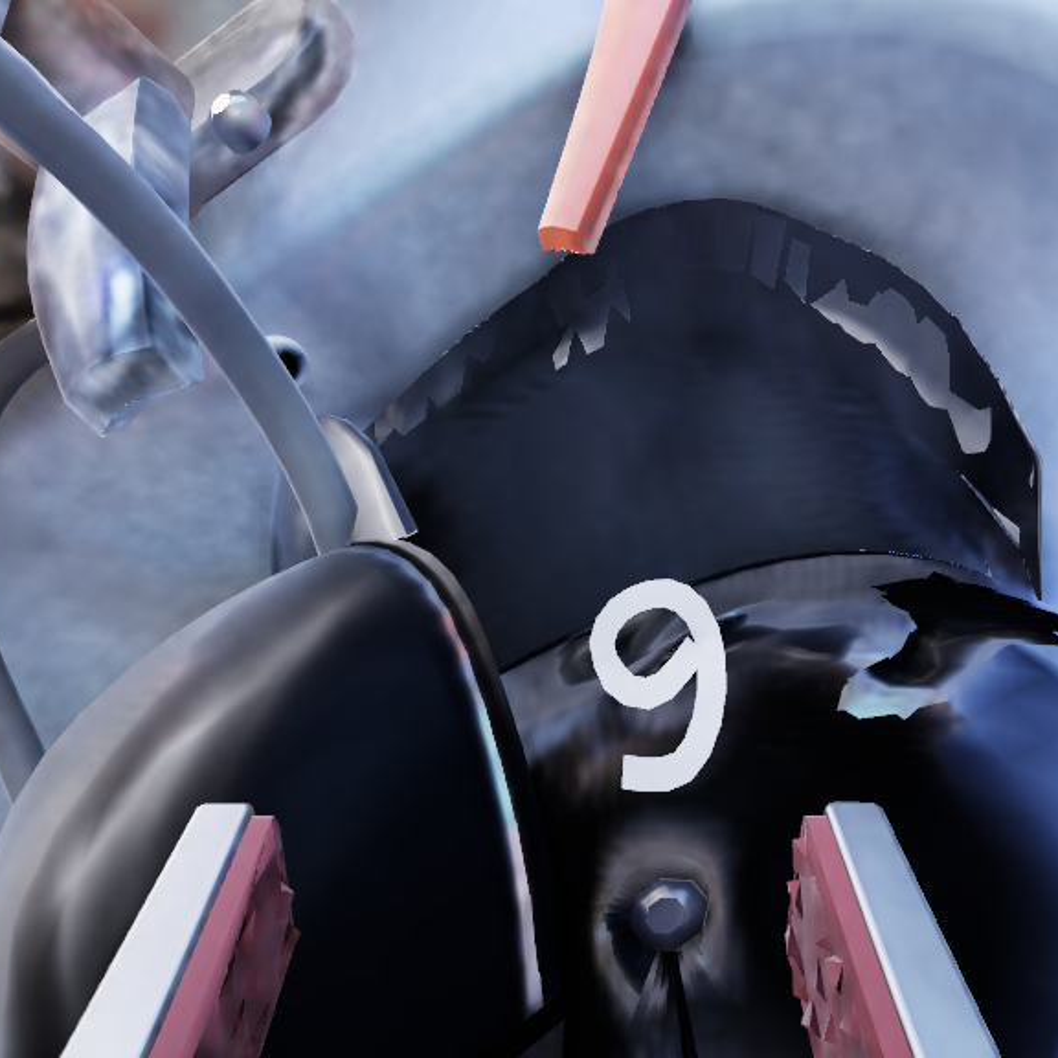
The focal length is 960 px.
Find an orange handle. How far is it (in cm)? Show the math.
Position in the image: (590, 195)
Opposite edges: (575, 110), (640, 133)
Apparent size = sqrt((640 - 575)^2 + (133 - 110)^2) = 69 px
Physical size: about 1.6 cm
Distance from the camera = focal length * physical size / apparent size = 960 * 1.6 / 69 = 22.3 cm
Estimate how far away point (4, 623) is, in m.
0.317
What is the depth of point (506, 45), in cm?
25.1
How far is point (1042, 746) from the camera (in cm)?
15.1
